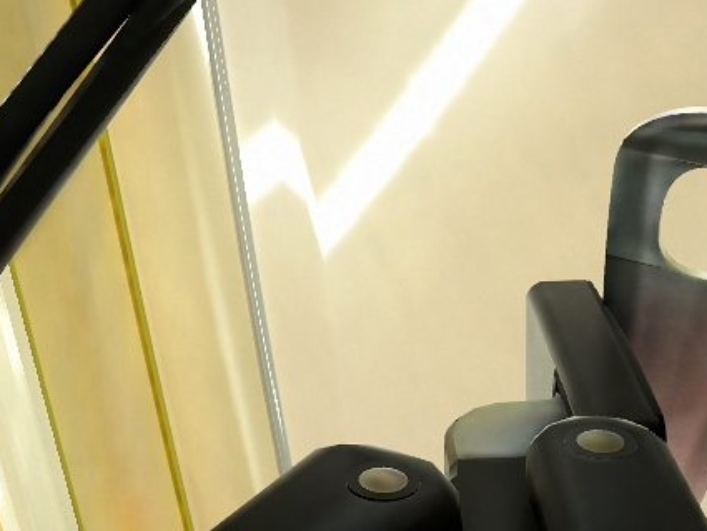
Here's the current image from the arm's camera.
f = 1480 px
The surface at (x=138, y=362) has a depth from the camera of nineteen centimetres.
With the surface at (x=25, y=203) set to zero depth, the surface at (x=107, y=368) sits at eight centimetres.
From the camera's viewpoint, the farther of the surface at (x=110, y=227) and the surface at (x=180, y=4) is the surface at (x=110, y=227).
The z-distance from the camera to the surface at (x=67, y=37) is ten centimetres.
